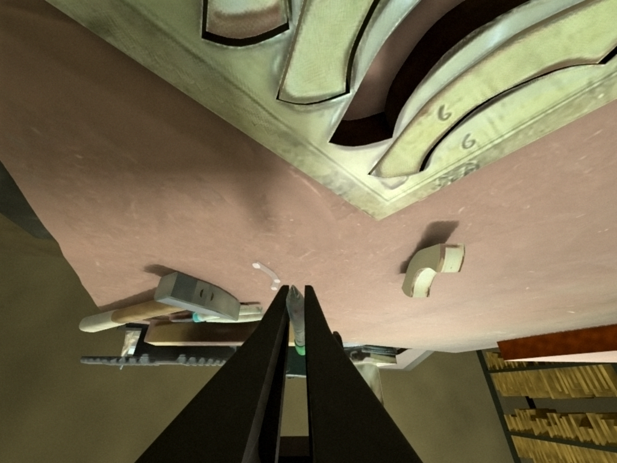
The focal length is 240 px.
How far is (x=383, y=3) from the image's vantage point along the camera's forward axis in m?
0.067

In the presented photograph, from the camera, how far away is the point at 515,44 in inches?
2.98

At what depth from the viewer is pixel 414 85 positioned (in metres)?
0.087

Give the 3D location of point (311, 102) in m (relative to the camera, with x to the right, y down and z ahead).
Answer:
(0.001, -0.048, 0.090)

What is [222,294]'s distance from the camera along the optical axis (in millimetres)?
305

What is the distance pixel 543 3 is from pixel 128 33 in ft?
0.389

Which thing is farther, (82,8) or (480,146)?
(480,146)

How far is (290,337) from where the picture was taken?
0.430 metres

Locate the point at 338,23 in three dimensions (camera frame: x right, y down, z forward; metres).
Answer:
(0.009, -0.060, 0.071)

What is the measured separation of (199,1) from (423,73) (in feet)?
0.236

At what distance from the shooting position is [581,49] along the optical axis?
0.077 meters

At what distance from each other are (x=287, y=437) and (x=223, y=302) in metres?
0.174

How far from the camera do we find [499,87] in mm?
86

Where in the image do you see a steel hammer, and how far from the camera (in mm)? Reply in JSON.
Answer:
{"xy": [171, 287], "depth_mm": 253}

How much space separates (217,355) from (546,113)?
62.5cm

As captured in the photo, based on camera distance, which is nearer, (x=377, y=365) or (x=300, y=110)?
(x=300, y=110)

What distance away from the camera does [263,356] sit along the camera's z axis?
6.6 cm

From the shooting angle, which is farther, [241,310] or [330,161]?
[241,310]
